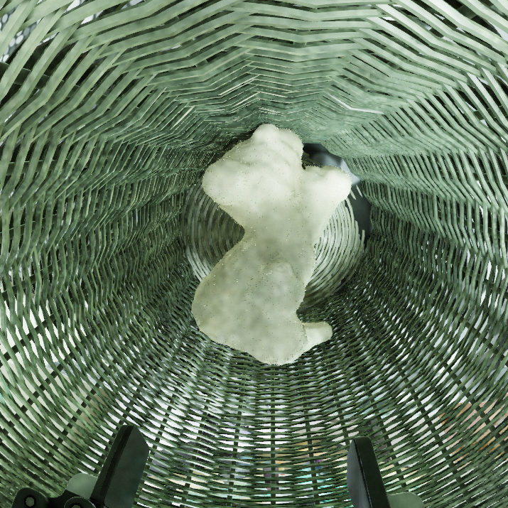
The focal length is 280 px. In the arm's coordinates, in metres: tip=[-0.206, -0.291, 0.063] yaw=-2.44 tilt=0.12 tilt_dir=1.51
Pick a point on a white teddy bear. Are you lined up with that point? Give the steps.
White teddy bear: at (249, 314)
Where the gripper would land: (262, 328)
Error right in the image ≈ -0.008 m
Error up in the image ≈ 0.004 m
Image right, in the arm's axes = (cos(yaw), sin(yaw)) = (cos(-2.44), sin(-2.44)) = (-0.764, -0.645)
Image up, in the arm's axes = (-sin(yaw), cos(yaw)) = (0.645, -0.764)
Move = error right · image right + error up · image up = -0.008 · (-0.764, -0.645) + 0.004 · (0.645, -0.764) = (0.009, 0.002) m
New position = tip + move = (-0.206, -0.291) + (0.009, 0.002) = (-0.197, -0.289) m
Length of the move = √(0.009² + 0.002²) = 0.009 m
Lined up (within 0.02 m)? 0.009 < 0.02, so yes
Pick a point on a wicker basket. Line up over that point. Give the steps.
Wicker basket: at (163, 204)
Where the gripper would land: (262, 328)
Error right in the image ≈ -0.084 m
Error up in the image ≈ 0.058 m
Image right, in the arm's axes = (cos(yaw), sin(yaw)) = (cos(-2.44), sin(-2.44)) = (-0.764, -0.645)
Image up, in the arm's axes = (-sin(yaw), cos(yaw)) = (0.645, -0.764)
Move = error right · image right + error up · image up = -0.084 · (-0.764, -0.645) + 0.058 · (0.645, -0.764) = (0.102, 0.010) m
New position = tip + move = (-0.206, -0.291) + (0.102, 0.010) = (-0.104, -0.281) m
Length of the move = √(0.102² + 0.010²) = 0.102 m
Already lined up (within 0.02 m)? 0.102 ≥ 0.02, so no
